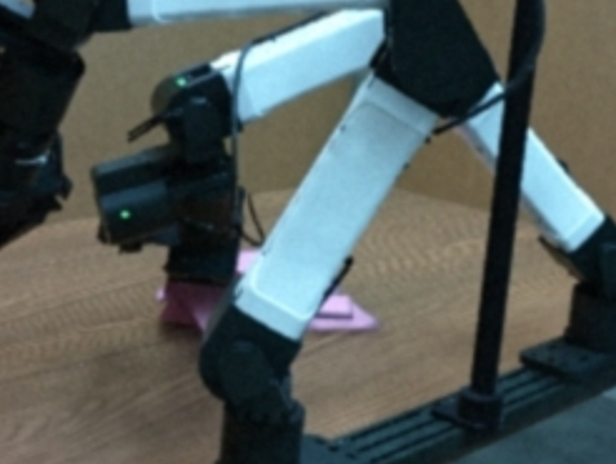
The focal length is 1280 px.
please estimate depth for pixel [594, 156]
(in centimetres) Return JSON.
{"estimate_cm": 194.6}
Please report the distance between the lens and pixel [502, 159]. (in centimetres) Return JSON.
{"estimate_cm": 110.8}
From where the camera sits, does pixel [446, 26] lie nearer than pixel [141, 169]? Return JSON.
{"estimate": true}
Pixel [462, 209] and pixel [41, 274]: which one is nearer to the camera? Return JSON.
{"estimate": "pixel [41, 274]"}
